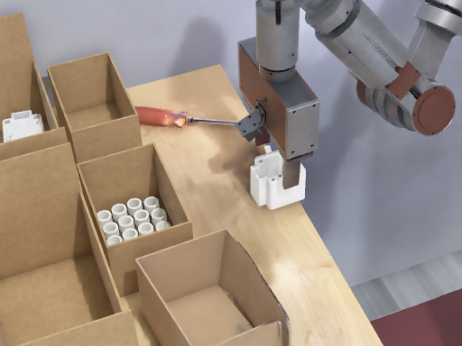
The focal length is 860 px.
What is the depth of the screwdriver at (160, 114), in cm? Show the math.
Real span: about 2.9 cm
Edges: (159, 126), (161, 108)
Apparent span = sqrt((161 - 159)^2 + (126 - 108)^2) = 18 px
Depth = focal length * real span / apparent span = 860 * 2.9 / 18 = 138.6 cm
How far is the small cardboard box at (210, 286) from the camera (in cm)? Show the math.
Real span: about 16.5 cm
Edges: (138, 286), (269, 286)
Apparent span = 269 - 138 = 131 px
Depth = focal length * real span / apparent span = 860 * 16.5 / 131 = 108.3 cm
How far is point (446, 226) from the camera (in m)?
2.071
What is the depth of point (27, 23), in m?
1.276
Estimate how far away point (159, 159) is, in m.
1.159
